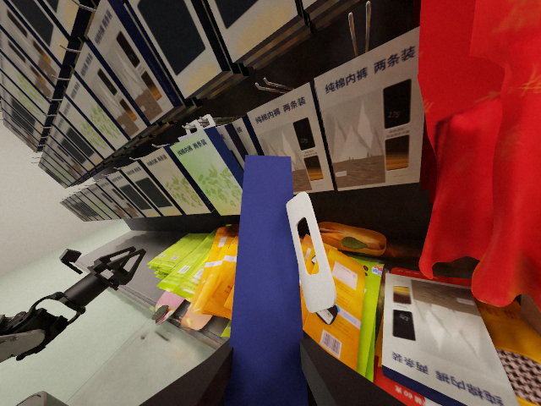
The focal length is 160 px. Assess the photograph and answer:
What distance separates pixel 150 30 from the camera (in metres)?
0.32

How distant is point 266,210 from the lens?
94 millimetres

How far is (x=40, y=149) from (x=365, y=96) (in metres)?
1.98

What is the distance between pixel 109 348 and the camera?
68.8 cm

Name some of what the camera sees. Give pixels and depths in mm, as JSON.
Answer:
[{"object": "leaf patterned box", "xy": [205, 148], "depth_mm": 326}, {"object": "blue white box", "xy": [456, 353], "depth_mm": 241}, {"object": "pink packet", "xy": [172, 304], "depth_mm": 556}, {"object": "dark blue box", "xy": [260, 306], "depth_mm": 74}, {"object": "green packet", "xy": [369, 289], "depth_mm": 389}]

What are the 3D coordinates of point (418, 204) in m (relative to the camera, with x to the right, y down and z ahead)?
(0.425, 0.004, 0.468)

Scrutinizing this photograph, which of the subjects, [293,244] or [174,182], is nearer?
[293,244]

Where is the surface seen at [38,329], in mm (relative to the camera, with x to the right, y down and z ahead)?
(-467, 255, 327)

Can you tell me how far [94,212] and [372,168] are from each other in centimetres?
147.6

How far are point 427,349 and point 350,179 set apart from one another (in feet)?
0.97

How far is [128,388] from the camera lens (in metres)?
0.53

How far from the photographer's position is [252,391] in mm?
62

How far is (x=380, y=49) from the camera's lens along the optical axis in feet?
0.64

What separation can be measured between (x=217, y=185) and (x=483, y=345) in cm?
52.0

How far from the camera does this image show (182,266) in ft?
1.75

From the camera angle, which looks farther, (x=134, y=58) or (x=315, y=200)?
(x=315, y=200)

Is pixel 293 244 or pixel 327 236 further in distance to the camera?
pixel 327 236

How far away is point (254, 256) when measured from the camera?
83 mm
